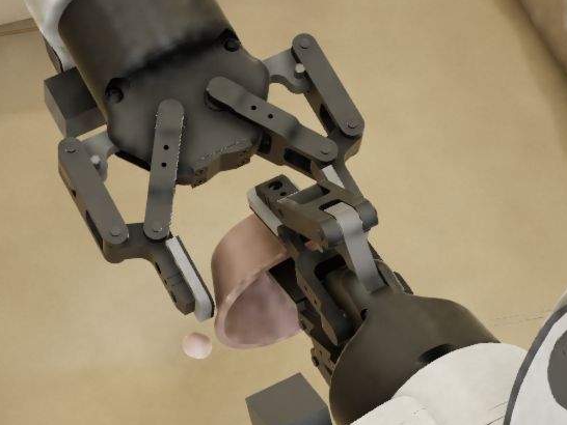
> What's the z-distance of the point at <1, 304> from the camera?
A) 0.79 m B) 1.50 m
B) 1.50 m
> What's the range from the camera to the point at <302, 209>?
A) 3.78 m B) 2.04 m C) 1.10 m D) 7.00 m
C) 1.10 m
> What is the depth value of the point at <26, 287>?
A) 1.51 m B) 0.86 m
A) 1.51 m
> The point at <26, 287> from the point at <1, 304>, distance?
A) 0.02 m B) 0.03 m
A) 0.02 m
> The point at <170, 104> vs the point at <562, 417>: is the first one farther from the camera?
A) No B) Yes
B) Yes
